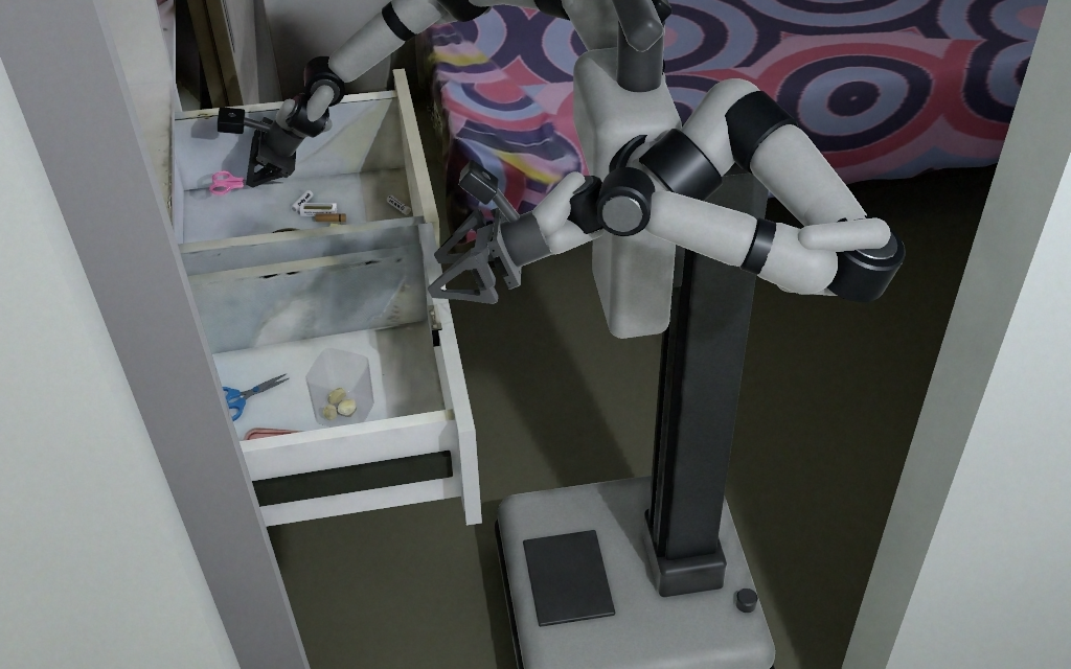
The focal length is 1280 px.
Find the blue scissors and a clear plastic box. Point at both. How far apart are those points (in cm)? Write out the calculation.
Blue scissors: at (269, 385), depth ≈ 193.3 cm
Clear plastic box: at (354, 373), depth ≈ 188.5 cm
Gap in the image plane ≈ 13.7 cm
Depth gap = 193.3 − 188.5 = 4.8 cm
Straight-line distance = √(gap in the image plane² + depth gap²) = √(13.7² + 4.8²) = 14.5 cm
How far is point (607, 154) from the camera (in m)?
1.643
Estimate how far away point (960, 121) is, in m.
3.311
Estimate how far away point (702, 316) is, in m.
1.954
